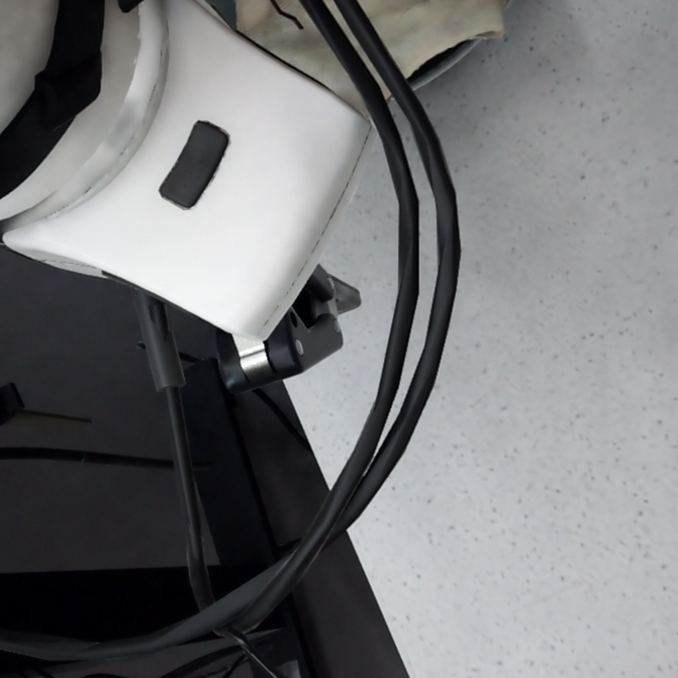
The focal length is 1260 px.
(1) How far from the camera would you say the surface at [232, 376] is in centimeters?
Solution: 41 cm
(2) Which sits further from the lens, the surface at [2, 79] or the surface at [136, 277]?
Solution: The surface at [136, 277]
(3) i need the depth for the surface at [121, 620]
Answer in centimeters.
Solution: 115 cm
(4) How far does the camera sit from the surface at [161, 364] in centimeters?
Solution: 35 cm
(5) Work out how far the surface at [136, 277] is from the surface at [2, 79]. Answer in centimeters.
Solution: 6 cm
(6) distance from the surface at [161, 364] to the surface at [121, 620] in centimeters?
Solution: 85 cm
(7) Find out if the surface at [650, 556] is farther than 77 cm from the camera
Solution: No
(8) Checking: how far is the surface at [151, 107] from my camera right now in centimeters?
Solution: 30 cm
